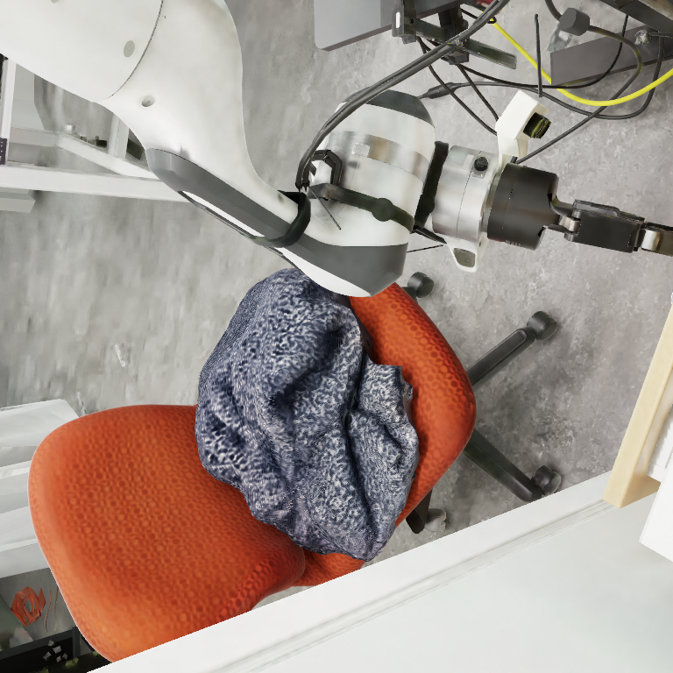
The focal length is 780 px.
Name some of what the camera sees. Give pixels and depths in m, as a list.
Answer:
- dark blue blanket (341, 486): 1.331 m

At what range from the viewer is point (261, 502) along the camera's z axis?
1.389 metres

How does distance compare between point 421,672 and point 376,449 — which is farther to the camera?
point 376,449

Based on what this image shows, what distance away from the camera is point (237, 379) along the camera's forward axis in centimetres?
137.3

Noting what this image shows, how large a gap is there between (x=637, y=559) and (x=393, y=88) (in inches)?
57.87

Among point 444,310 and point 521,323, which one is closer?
point 521,323

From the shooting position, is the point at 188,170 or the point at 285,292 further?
the point at 285,292

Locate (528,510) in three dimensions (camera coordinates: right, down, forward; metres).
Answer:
(0.207, 0.187, 0.835)

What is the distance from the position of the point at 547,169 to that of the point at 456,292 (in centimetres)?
35.5

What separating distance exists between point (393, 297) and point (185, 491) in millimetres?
531

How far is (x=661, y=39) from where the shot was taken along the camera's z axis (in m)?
1.344

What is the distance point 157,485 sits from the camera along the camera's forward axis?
144.3 cm

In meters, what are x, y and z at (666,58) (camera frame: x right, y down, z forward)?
(0.597, -0.503, 1.403)

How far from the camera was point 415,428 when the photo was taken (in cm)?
132.6

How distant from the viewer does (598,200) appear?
5.208 ft

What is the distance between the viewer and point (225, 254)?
2.498 m

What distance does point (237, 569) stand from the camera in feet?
4.368

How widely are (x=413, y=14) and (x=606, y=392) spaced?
95.3cm
